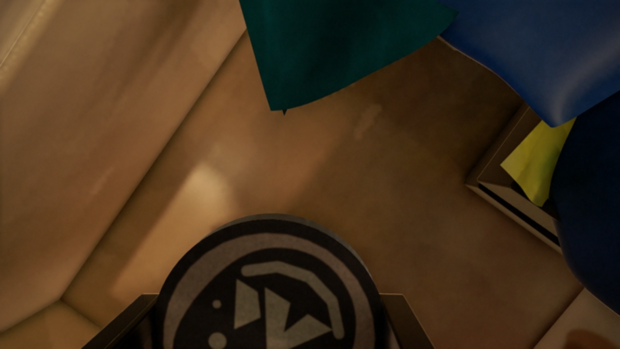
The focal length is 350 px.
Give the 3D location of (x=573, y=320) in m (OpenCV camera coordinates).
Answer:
(0.101, 0.056, 0.135)

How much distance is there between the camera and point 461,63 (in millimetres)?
137

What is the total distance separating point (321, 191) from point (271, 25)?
0.086 m

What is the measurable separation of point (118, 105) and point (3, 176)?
1.23 inches

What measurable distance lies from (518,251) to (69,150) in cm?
15.9

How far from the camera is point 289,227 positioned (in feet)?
0.278

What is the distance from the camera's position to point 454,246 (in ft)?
0.467

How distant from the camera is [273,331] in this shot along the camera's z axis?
0.088 meters

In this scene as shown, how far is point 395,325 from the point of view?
3.10 inches

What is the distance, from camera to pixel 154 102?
11.2cm

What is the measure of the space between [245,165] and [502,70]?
0.331 ft

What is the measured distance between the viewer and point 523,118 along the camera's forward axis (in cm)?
12.1

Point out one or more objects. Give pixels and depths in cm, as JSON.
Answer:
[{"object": "yellow band", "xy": [540, 154], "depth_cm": 9.1}]

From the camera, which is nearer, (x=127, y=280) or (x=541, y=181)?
(x=541, y=181)

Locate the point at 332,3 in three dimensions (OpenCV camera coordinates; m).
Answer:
(0.004, -0.030, 0.061)

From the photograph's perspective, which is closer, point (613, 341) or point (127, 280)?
point (613, 341)

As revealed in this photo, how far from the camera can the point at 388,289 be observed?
5.68 inches

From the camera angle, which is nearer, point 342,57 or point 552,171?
point 342,57
